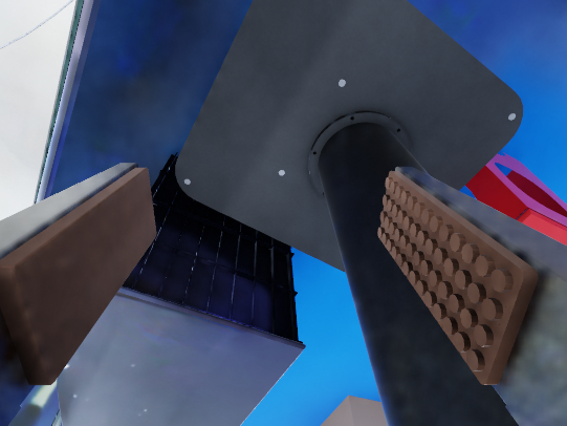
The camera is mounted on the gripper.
Q1. Determine whether point (x=86, y=81) is located at a distance greater than 200 cm from the camera. Answer yes or no.
A1. no

Q2. Report the depth value at point (x=104, y=211). Report lengths in cm.
A2. 6.6 cm

Q3. If you measured from the camera, how much farther would point (x=238, y=125) be than point (x=475, y=389) in cm?
A3. 41.8 cm

Q4. What is the true 3D distance from point (x=475, y=389) to point (x=86, y=81) in cm?
A4. 107.8 cm

Q5. depth of point (x=497, y=418)
Report lengths in cm.
A5. 19.7 cm

Q6. How far from the camera would you say point (x=125, y=54) is in cm?
A6. 90.2 cm

